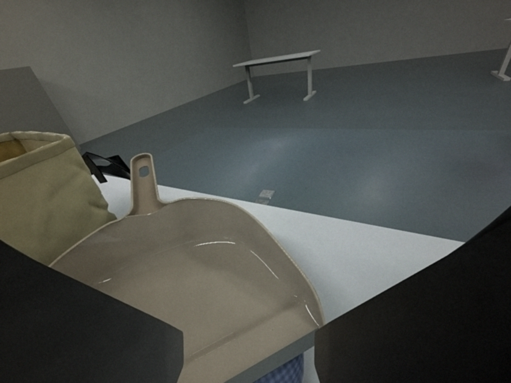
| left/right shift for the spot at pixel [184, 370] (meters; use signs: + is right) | -0.05 |
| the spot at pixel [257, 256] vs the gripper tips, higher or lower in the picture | higher |
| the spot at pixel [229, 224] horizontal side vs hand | left |
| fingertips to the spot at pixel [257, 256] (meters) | 0.17 |
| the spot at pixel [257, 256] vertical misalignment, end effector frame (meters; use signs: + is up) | -0.03 |
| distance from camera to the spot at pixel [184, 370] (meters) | 0.16 |
